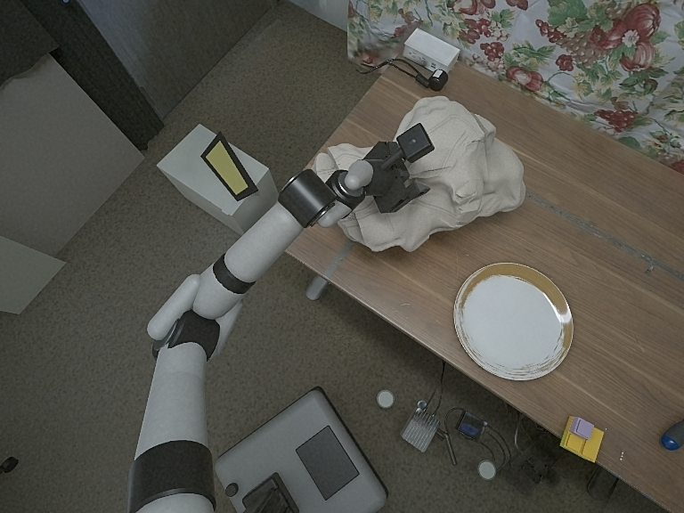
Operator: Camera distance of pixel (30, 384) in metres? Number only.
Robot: 1.7
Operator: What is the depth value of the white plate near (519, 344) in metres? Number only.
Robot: 0.9
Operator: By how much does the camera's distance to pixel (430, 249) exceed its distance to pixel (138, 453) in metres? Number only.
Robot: 0.5
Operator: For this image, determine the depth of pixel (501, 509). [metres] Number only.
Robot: 1.6
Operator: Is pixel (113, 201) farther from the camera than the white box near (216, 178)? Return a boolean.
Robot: true
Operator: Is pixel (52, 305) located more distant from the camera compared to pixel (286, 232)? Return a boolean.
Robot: true
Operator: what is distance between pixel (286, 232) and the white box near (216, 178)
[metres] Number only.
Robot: 1.2
